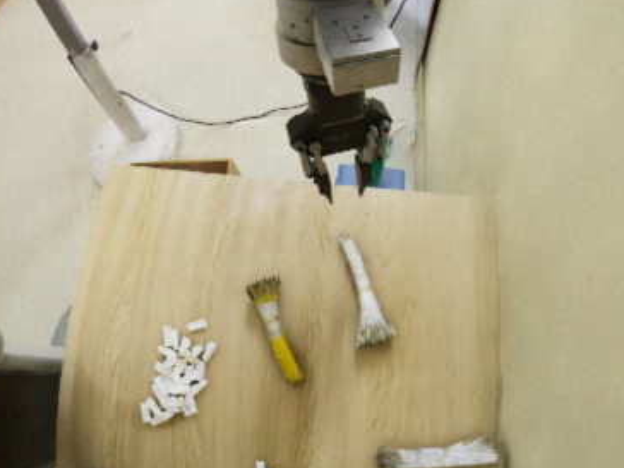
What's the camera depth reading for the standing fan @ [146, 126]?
57.1 in
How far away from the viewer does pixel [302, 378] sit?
18.8 in
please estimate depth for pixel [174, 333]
19.9 in
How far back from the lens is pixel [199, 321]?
20.1 in
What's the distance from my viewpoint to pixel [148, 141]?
56.1 in
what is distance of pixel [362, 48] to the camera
7.6 in
